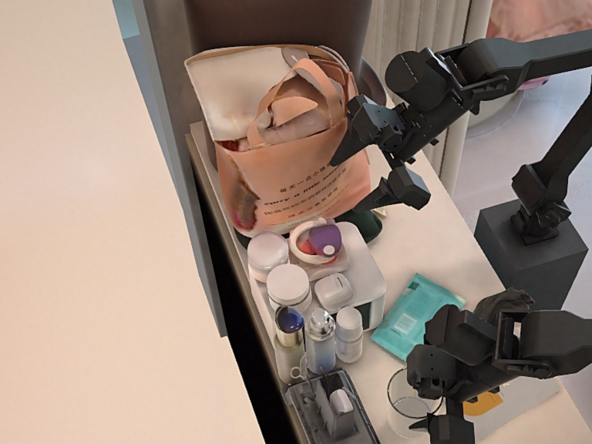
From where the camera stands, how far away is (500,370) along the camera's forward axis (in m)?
1.008

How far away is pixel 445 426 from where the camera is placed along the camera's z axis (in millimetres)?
1043

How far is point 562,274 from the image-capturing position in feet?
4.799

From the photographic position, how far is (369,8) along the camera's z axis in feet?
4.477

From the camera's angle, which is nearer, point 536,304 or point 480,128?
point 536,304

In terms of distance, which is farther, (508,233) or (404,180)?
(508,233)

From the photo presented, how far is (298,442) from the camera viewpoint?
4.260 feet

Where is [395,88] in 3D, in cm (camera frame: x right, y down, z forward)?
(12.3, -16.7, 101.4)

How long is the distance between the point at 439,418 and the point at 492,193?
164.5cm

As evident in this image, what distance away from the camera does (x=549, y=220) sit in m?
1.344

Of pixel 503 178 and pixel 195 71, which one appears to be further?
pixel 503 178

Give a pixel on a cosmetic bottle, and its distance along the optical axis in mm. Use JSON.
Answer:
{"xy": [315, 346], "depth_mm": 1215}

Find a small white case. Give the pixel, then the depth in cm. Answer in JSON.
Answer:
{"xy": [337, 296], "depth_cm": 124.1}

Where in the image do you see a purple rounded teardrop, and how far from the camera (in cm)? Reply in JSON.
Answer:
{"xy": [327, 247], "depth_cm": 125.4}

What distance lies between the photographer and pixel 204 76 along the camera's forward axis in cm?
122.1

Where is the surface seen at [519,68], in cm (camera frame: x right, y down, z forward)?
(28.3, -19.4, 103.3)

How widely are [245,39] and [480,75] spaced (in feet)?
1.292

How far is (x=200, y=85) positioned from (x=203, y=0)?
0.432 feet

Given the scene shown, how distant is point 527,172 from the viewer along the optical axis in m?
1.316

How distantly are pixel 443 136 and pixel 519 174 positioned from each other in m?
0.773

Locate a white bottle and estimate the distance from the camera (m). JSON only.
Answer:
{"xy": [349, 348], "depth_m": 1.255}
